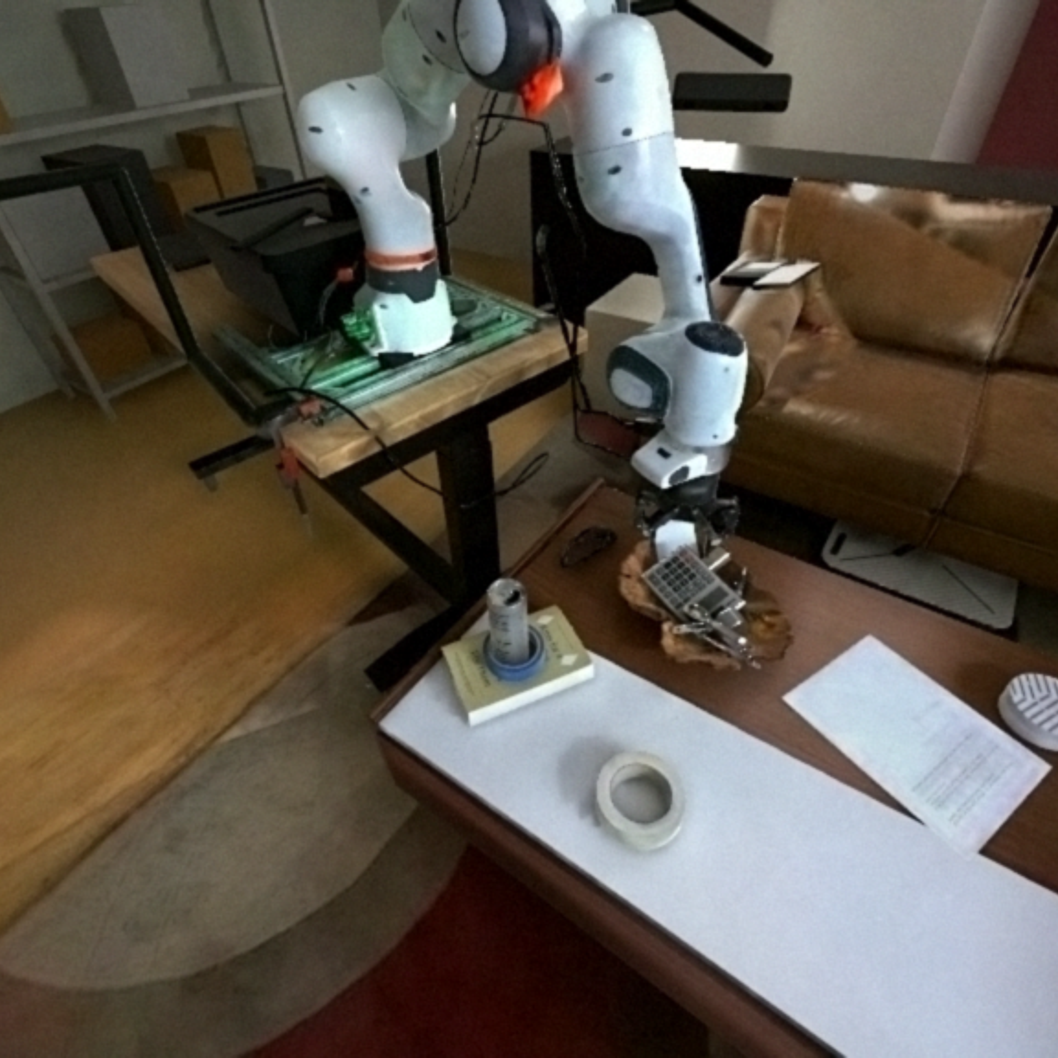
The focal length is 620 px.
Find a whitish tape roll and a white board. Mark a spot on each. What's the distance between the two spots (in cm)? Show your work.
Whitish tape roll: at (651, 770), depth ≈ 83.4 cm
White board: at (855, 959), depth ≈ 69.1 cm
Difference across the image ≈ 25.2 cm
Depth difference = 83.4 − 69.1 = 14.3 cm
Distance = √(difference across the image² + depth difference²) = √(25.2² + 14.3²) = 29.0 cm
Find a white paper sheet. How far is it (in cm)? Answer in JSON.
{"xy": [891, 726], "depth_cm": 89.9}
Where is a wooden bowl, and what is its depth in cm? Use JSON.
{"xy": [678, 652], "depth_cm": 95.8}
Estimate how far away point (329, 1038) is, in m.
0.979
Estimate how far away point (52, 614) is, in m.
1.692
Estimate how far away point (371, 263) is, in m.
1.002
